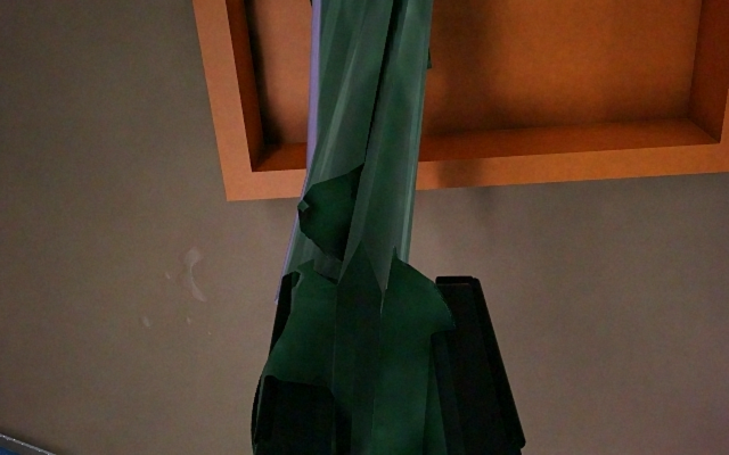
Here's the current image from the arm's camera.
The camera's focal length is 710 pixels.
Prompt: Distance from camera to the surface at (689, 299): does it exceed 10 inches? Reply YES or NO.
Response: YES.

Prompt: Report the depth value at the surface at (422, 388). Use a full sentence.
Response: The estimated depth of the surface at (422, 388) from the camera is 3.3 inches.

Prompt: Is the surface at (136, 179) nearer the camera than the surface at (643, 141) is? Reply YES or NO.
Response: NO.

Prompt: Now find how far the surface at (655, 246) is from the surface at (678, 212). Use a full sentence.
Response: The surface at (655, 246) lies at a distance from the surface at (678, 212) of about 1.4 inches.

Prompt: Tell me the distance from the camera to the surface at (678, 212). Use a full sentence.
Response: From the lens, the surface at (678, 212) is about 23.4 inches away.

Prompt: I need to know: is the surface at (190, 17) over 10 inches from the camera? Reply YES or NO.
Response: YES.

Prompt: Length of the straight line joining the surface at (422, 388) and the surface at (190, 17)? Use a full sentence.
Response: The vector from the surface at (422, 388) to the surface at (190, 17) has a length of 19.9 inches.

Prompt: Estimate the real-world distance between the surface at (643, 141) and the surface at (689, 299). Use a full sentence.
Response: The distance separating the surface at (643, 141) and the surface at (689, 299) is roughly 7.6 inches.

